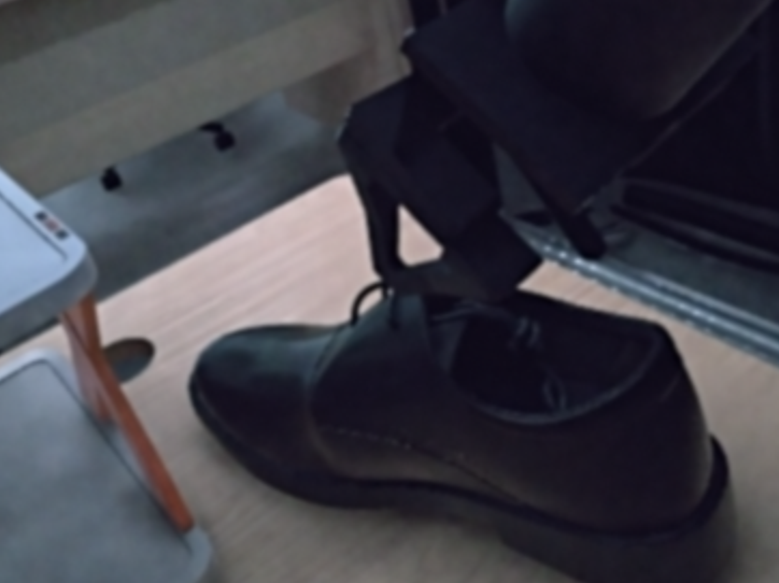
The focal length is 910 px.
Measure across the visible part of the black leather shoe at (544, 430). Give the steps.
Actual size ≈ 26.3 cm
Edge pixels: (225, 333), (733, 488)
Size in pixels = √((733 − 225)² + (488 − 333)²) = 531 px
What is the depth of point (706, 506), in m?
0.354
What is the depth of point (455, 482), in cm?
40.6
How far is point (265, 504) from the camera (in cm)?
46.1
